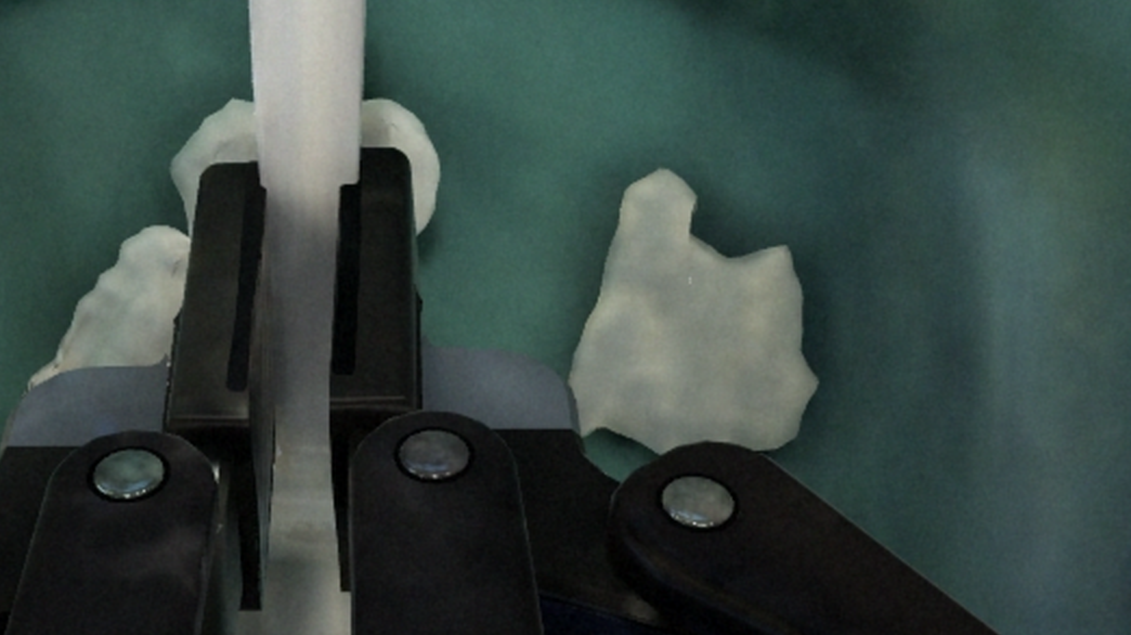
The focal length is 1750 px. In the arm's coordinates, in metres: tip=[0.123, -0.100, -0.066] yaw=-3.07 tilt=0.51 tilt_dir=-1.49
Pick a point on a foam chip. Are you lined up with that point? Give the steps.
Foam chip: at (690, 330)
Where the gripper would land: (326, 210)
Offset right in the image ≈ 0.041 m
Offset up in the image ≈ -0.014 m
Image right, in the arm's axes = (cos(yaw), sin(yaw)) = (cos(-3.07), sin(-3.07)) = (-0.997, -0.072)
Image up, in the arm's axes = (-sin(yaw), cos(yaw)) = (0.072, -0.997)
Move = offset right × image right + offset up × image up = 0.041 × (-0.997, -0.072) + (-0.014) × (0.072, -0.997) = (-0.042, 0.011) m
Target = tip + move = (0.123, -0.100) + (-0.042, 0.011) = (0.081, -0.089) m
Distance to move = √((-0.042)² + 0.011²) = 0.043 m
Lined up (within 0.02 m)? 0.043 ≥ 0.02, so no
